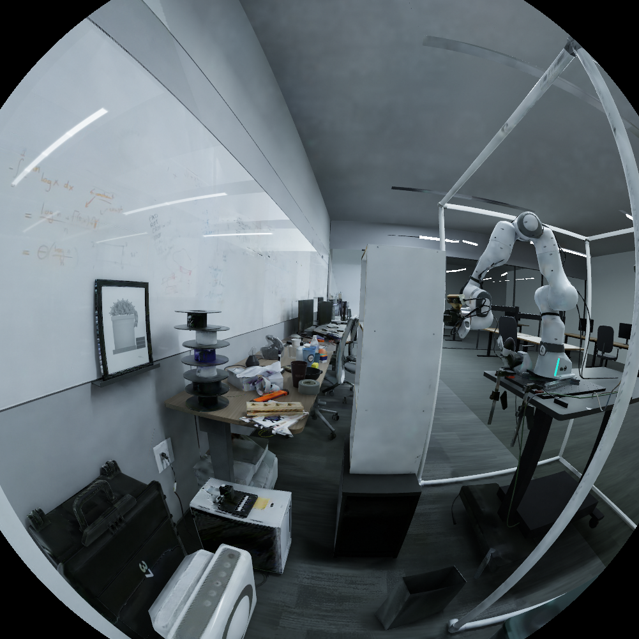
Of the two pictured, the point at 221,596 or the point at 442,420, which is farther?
the point at 442,420

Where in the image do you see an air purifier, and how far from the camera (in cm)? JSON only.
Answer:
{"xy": [225, 583], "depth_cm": 40.2}

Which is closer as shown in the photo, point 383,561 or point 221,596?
point 221,596

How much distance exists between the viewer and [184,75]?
744mm

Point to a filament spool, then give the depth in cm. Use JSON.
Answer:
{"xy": [214, 390], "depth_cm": 100.8}

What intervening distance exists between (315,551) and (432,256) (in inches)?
55.93

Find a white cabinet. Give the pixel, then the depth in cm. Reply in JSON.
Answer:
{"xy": [383, 390], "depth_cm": 92.1}

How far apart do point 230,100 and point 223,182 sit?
60.1cm

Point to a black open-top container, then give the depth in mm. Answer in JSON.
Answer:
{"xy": [437, 585], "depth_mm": 582}

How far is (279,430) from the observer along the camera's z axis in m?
0.87

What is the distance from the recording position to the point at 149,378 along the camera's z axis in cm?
92.0

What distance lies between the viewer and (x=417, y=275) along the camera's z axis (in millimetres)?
878

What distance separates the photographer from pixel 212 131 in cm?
113.1

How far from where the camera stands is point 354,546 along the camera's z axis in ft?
2.88

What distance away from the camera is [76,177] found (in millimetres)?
463

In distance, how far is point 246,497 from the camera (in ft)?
2.77

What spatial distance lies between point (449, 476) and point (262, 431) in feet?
5.26

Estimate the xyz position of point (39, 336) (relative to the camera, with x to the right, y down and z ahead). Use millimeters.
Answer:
(-765, 47, 422)

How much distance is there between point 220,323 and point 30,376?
3.867 ft

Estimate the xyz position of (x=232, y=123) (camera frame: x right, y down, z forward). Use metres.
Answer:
(-0.563, -1.279, 1.312)

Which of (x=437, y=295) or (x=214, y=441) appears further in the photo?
(x=214, y=441)
